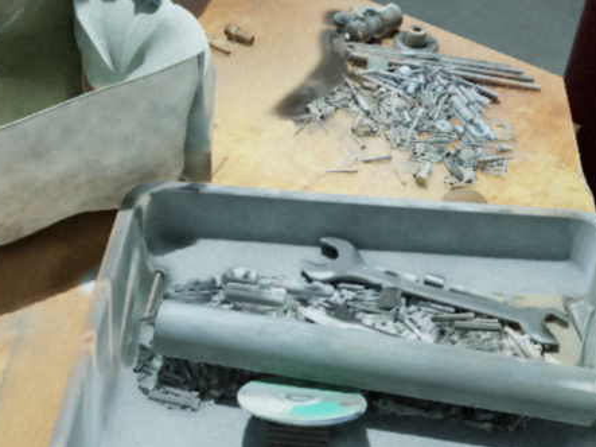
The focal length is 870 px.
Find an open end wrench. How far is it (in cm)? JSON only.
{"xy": [332, 271], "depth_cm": 70.1}
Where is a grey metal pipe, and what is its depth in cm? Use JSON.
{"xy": [241, 350], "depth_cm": 60.2}
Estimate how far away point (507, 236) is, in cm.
73.8
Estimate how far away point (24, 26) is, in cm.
78.8
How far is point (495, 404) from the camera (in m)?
0.60
